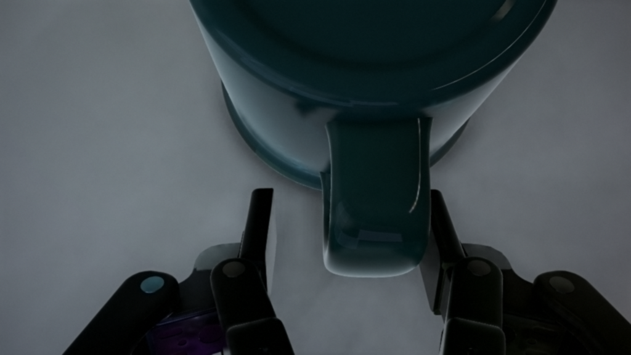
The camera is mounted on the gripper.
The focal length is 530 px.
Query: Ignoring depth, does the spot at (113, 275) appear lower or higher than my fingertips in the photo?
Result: Lower
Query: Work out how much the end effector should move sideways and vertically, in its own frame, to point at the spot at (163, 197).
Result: 70 mm to the left; 15 mm down
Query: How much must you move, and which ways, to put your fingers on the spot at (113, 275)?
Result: 88 mm to the left; 37 mm down; 9 mm forward
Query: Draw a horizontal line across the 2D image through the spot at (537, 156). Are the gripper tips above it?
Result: No
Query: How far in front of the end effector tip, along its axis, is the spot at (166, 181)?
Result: About 34 mm
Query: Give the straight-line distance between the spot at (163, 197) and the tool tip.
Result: About 78 mm
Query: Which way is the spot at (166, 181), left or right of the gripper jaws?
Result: Left
